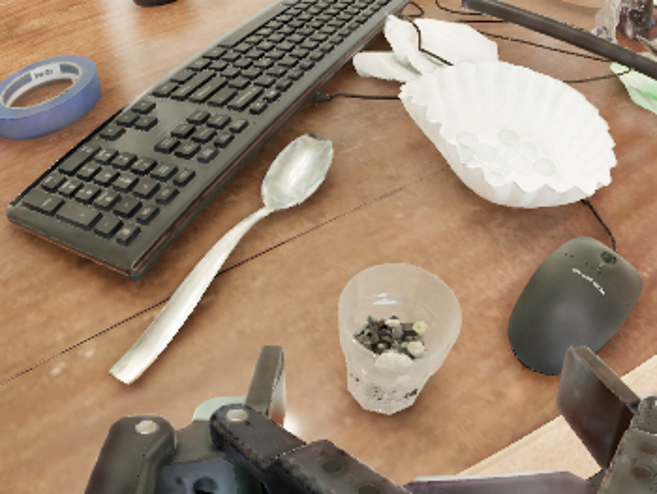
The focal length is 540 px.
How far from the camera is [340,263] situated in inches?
12.74

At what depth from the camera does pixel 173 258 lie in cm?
32.3

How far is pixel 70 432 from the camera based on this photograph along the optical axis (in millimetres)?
242

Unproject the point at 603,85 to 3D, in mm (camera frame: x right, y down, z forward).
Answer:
(288, -173, 503)

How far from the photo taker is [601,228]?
1.164 feet

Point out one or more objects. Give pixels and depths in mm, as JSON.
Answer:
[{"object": "black computer mouse", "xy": [577, 282], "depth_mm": 275}, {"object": "small translucent cup", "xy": [398, 284], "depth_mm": 249}, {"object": "black keyboard", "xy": [166, 134], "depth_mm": 381}, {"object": "blue tape roll", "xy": [15, 130], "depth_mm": 401}]

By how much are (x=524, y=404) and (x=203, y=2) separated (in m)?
0.567

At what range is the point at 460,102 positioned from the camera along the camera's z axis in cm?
41.1

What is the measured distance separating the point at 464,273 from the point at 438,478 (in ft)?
0.783

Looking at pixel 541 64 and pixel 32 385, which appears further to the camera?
pixel 541 64

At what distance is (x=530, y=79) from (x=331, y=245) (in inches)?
8.50

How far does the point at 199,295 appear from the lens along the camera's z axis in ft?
0.958

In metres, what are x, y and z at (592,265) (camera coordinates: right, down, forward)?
(0.152, 0.009, 0.286)

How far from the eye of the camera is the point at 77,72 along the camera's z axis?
0.452 metres

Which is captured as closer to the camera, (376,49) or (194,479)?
(194,479)

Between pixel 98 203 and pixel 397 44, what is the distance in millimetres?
311

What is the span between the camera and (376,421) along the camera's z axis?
255mm

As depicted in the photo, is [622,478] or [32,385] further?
[32,385]
